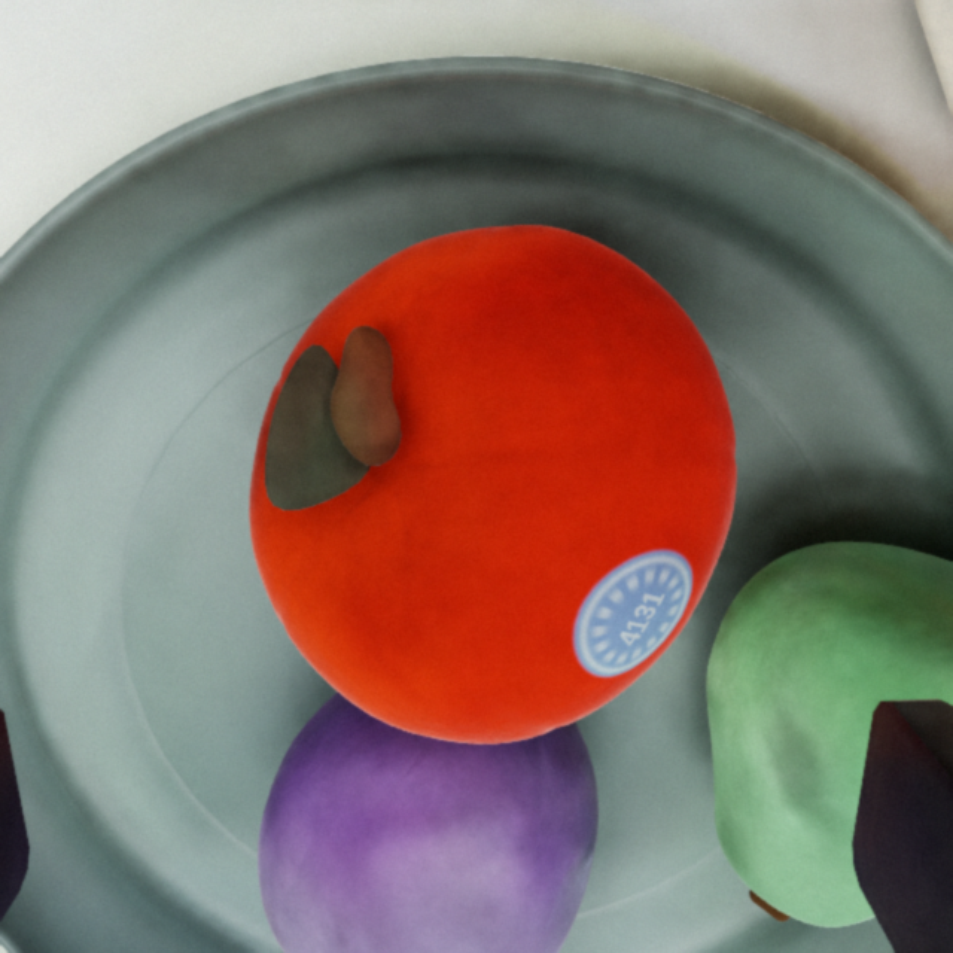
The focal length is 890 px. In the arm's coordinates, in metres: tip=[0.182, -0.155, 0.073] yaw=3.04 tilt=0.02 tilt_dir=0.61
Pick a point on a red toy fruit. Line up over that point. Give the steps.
Red toy fruit: at (569, 456)
Where the gripper would land: (450, 620)
Gap right in the image ~ 0.016 m
Gap up in the image ~ 0.023 m
Image right, in the arm's axes = (cos(yaw), sin(yaw)) = (cos(3.04), sin(3.04)) = (-0.995, 0.101)
Image up, in the arm's axes = (-sin(yaw), cos(yaw)) = (-0.101, -0.995)
Move = gap right * image right + gap up * image up = 0.016 * (-0.995, 0.101) + 0.023 * (-0.101, -0.995) = (-0.018, -0.021) m
Target = tip + move = (0.182, -0.155) + (-0.018, -0.021) = (0.164, -0.176) m
Distance to move = sqrt((-0.018)**2 + (-0.021)**2) = 0.028 m
Lined up to begin with (within 0.02 m)? 0.028 >= 0.02, so no
